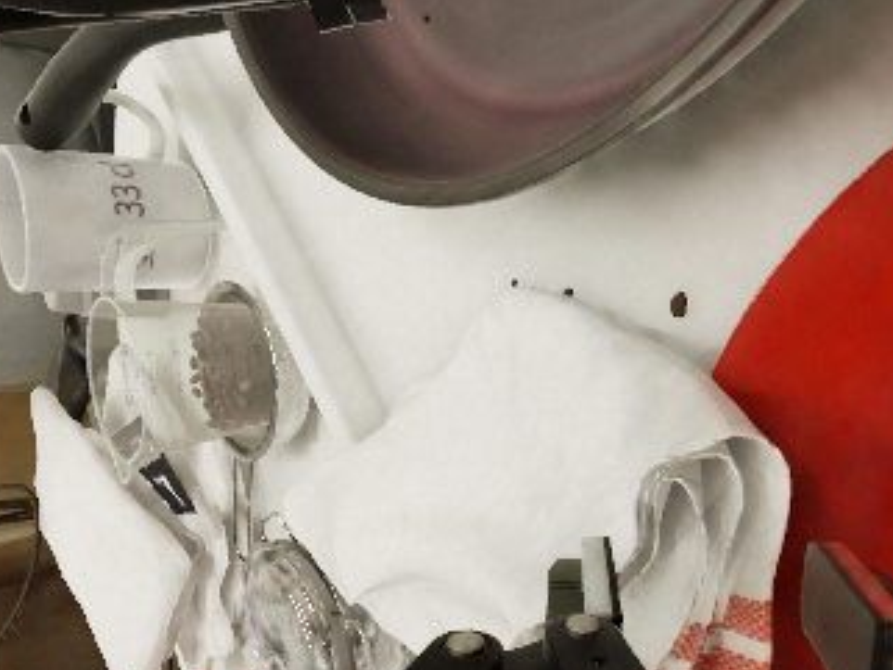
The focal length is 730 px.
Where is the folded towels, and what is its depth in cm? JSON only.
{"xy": [109, 532], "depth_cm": 46.4}
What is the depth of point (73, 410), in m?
0.975
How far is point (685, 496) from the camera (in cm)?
18.6
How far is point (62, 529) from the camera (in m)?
0.527
